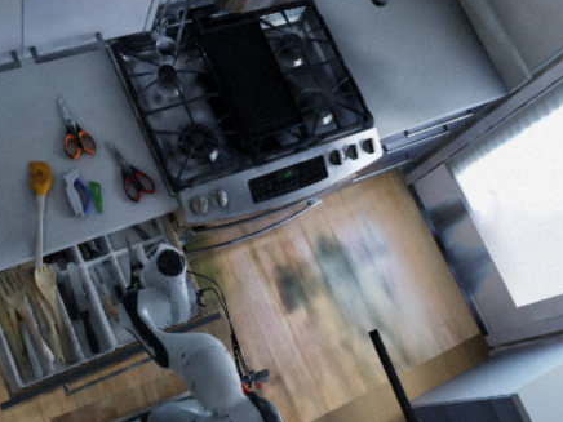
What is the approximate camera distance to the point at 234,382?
53.33 inches

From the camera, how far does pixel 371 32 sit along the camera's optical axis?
2.59m

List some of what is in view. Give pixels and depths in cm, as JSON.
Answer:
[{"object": "black griddle", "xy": [255, 110], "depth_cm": 222.7}, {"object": "wooden slotted spoon", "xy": [41, 284], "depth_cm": 197.2}]

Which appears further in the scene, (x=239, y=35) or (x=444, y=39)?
(x=444, y=39)

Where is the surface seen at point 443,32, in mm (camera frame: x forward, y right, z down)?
(2715, 630, -695)

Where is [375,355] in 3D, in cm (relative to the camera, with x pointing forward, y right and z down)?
(316.6, 42.9, 66.6)

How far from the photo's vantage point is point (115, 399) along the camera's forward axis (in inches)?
78.17

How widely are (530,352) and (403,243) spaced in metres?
0.78

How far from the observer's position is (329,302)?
10.407ft

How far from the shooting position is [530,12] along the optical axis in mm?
2560

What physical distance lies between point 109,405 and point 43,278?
421 mm

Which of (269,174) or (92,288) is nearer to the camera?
(92,288)

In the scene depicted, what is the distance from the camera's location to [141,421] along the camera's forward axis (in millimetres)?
1944

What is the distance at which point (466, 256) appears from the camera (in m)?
3.33

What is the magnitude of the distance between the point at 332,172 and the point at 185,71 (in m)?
0.59

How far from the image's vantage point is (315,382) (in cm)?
302.4

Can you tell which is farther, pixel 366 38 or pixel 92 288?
pixel 366 38

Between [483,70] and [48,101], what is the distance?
5.421ft
